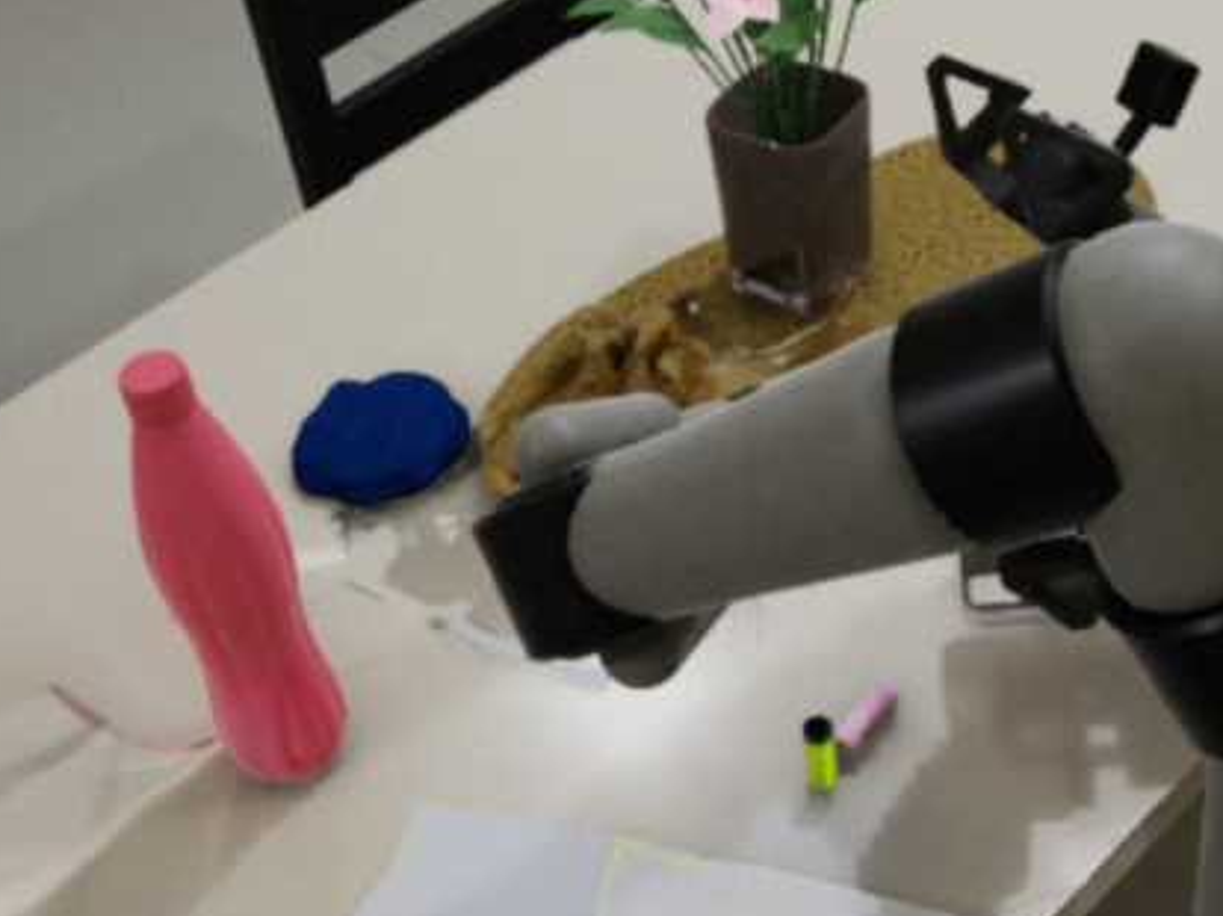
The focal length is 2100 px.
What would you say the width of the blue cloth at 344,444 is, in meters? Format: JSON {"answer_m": 0.12}
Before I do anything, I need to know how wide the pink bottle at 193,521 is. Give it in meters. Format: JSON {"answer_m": 0.07}
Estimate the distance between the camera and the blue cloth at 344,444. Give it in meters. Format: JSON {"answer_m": 1.43}
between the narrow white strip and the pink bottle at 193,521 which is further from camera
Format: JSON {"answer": "narrow white strip"}
